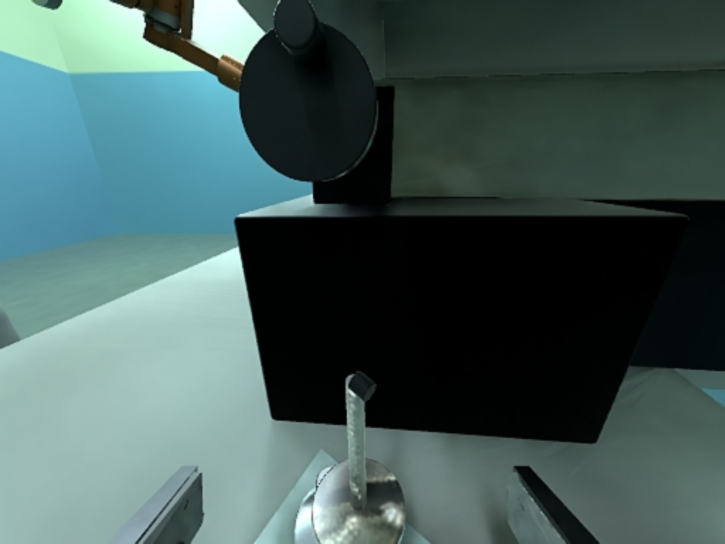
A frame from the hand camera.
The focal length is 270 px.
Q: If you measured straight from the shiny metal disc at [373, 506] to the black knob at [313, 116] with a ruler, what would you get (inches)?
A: 5.7 inches
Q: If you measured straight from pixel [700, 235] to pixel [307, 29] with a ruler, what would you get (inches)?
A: 10.7 inches
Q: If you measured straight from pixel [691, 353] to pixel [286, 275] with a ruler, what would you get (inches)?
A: 12.4 inches
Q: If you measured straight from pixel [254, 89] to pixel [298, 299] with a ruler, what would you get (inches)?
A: 3.6 inches
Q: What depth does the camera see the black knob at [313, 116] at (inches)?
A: 3.7 inches
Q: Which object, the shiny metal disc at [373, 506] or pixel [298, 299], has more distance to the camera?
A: pixel [298, 299]
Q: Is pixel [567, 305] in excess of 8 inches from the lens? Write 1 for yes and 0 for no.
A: 0
